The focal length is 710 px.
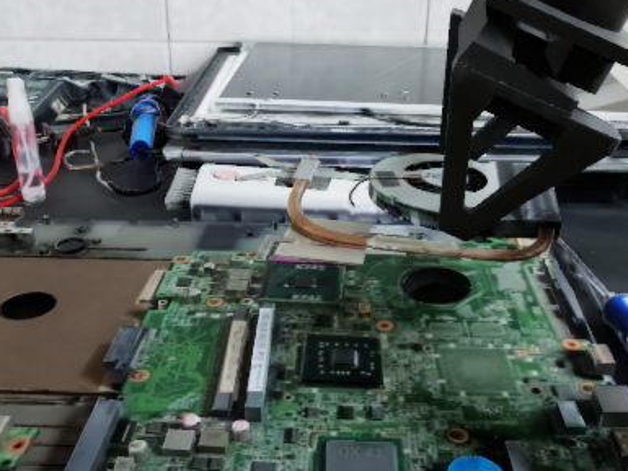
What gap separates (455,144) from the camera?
27.8 cm

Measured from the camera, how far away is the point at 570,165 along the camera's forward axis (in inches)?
10.56

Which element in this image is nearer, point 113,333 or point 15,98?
point 113,333

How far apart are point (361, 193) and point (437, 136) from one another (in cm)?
6.7

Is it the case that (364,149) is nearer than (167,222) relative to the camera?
No

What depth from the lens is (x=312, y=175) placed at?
344 mm

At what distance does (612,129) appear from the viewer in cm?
26.5

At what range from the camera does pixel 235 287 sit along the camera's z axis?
13.89 inches

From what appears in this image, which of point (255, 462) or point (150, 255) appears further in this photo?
point (150, 255)

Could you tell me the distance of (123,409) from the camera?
28.3 cm

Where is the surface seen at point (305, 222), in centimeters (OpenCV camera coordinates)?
(-0.3, -0.6, 30.5)

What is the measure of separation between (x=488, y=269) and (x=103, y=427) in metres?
0.208

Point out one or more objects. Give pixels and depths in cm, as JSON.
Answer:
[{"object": "green laptop motherboard", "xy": [265, 431], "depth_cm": 27.3}, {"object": "small dropper bottle", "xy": [28, 191], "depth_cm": 48.1}, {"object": "cooling fan", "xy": [398, 181], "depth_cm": 33.8}]

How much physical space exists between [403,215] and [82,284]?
177 mm

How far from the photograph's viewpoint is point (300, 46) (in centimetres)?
66.3

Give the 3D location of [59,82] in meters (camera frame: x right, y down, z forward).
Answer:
(-0.225, -0.136, 0.631)

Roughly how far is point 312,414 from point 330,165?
0.228 metres

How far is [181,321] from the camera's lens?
13.14 inches
